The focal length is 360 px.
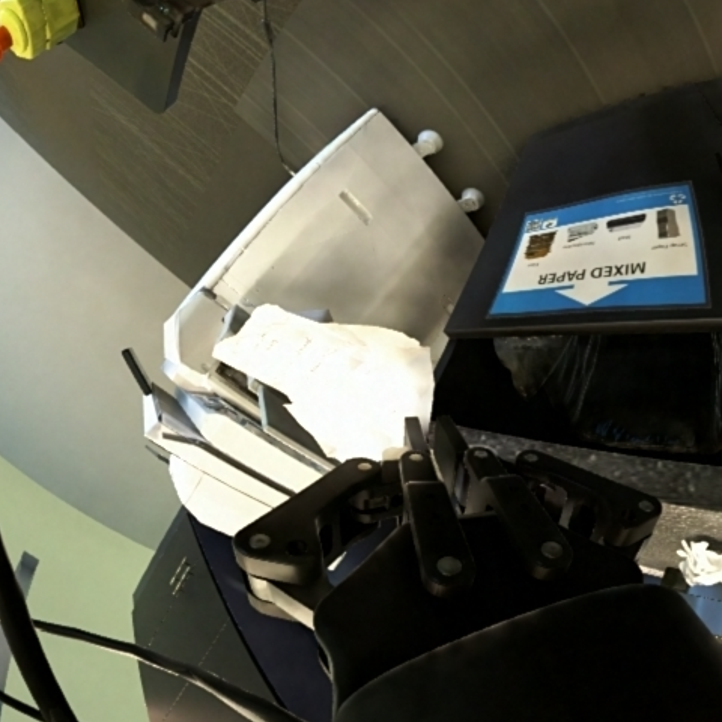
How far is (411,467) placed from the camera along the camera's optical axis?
0.384 ft

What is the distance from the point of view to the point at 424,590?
6.8cm

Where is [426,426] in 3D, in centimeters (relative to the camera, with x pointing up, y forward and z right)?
(-3.0, 15.9, 3.0)

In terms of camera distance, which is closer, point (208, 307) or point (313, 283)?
point (208, 307)

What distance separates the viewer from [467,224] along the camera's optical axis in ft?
3.541

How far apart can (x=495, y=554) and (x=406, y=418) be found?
89mm

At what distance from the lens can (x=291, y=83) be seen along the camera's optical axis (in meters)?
0.933

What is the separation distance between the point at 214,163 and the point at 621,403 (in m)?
1.935

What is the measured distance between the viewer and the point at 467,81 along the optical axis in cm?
69.9

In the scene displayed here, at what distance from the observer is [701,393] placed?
46.8 centimetres

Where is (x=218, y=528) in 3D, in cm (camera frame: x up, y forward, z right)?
(-35.1, 65.4, -29.5)

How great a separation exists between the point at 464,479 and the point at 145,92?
0.437m

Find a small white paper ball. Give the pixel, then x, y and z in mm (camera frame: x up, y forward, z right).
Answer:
(703, 560), at (-177, 175, 298)

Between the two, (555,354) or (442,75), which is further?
(442,75)

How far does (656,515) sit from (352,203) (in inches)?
34.85

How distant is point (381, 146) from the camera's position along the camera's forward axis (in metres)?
0.869

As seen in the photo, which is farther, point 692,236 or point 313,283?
point 313,283

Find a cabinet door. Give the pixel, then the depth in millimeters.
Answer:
[599, 202], 408 millimeters

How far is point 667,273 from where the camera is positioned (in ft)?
0.905
